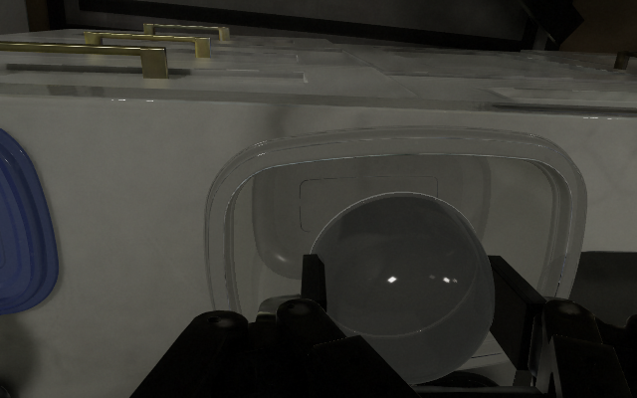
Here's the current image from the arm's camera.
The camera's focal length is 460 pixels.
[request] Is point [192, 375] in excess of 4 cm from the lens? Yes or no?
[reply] yes
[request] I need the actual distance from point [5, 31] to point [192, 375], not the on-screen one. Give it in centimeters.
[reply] 100.2 cm
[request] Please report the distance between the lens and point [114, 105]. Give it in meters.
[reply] 0.232 m
